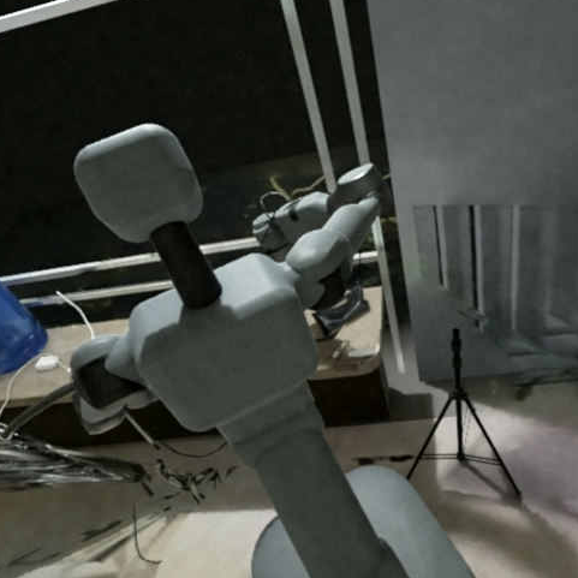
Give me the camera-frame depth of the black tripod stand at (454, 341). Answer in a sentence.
Looking through the camera, the black tripod stand at (454, 341) is about 1196 mm away.
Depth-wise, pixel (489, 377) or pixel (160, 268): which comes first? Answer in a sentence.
For pixel (489, 377) versus pixel (160, 268), closer to the camera is pixel (489, 377).
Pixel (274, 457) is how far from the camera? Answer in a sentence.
From the lens, pixel (274, 457) is about 935 mm away.
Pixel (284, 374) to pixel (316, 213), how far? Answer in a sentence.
From pixel (284, 374) to pixel (316, 213) it is 512 mm.
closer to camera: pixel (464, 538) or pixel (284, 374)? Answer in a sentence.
Out of pixel (464, 538) and pixel (284, 374), closest to the camera is pixel (284, 374).
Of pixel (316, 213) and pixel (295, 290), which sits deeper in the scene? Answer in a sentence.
Of pixel (316, 213) and pixel (295, 290), the more remote from the camera is pixel (316, 213).
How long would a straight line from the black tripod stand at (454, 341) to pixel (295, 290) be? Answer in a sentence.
A straight line from the black tripod stand at (454, 341) to pixel (295, 290) would be 601 mm long.
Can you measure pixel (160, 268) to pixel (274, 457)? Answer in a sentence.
A straight line from pixel (160, 268) to pixel (274, 457) would be 2618 mm long.
